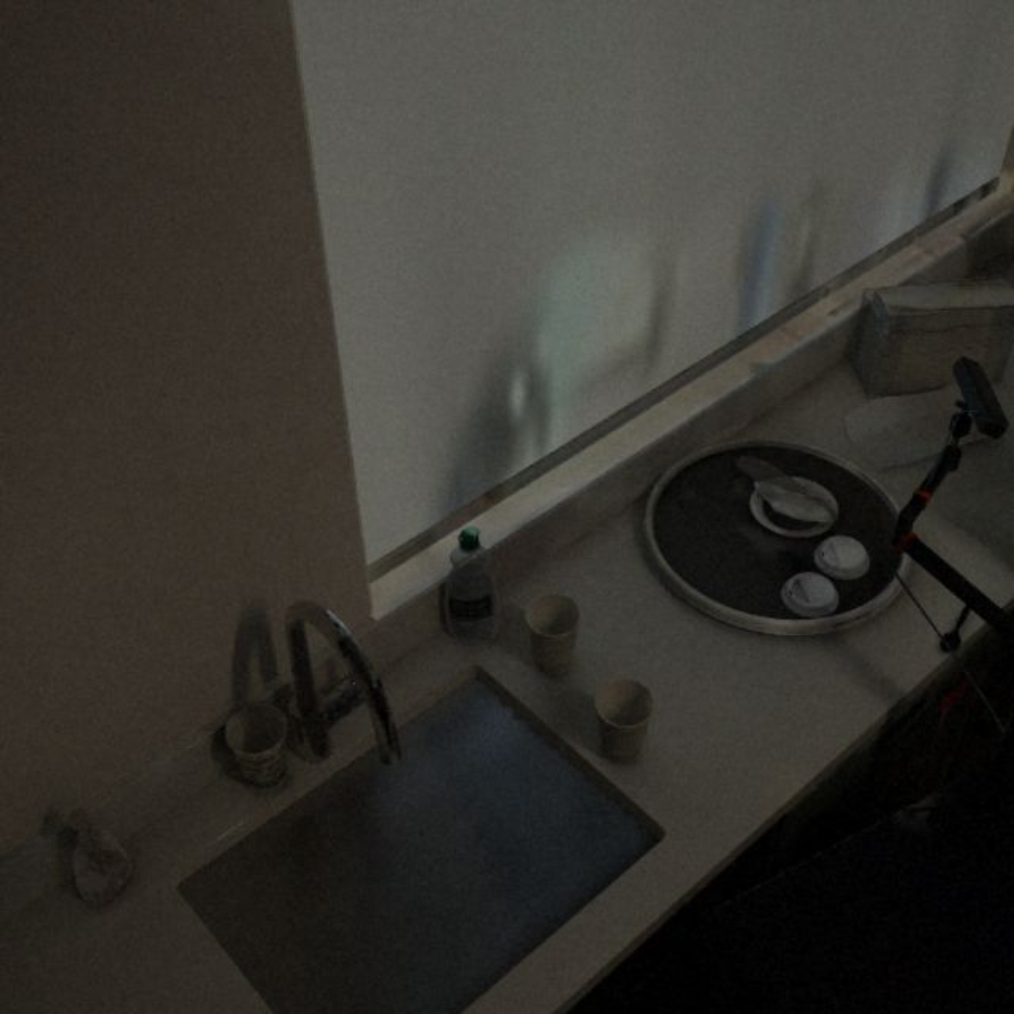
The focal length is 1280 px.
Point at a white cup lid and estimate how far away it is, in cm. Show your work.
Pixel: (846, 555)
Edge pixels: (814, 557), (869, 557)
Size in the image = 869 - 814 = 55 px
True size ≈ 9.0 cm
Distance = focal length × true size / size in the image = 1280 × 9.0 / 55 = 209.5 cm
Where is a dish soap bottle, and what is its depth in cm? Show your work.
Pixel: (466, 590)
Edge pixels: (446, 584), (495, 584)
Size in the image = 495 - 446 = 49 px
True size ≈ 7.7 cm
Distance = focal length × true size / size in the image = 1280 × 7.7 / 49 = 201.1 cm
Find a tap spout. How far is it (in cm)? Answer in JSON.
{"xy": [388, 747], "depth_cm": 162.8}
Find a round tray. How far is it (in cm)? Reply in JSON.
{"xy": [688, 518], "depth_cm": 223.2}
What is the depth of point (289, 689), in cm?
189.4
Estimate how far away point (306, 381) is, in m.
1.61
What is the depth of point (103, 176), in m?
1.27
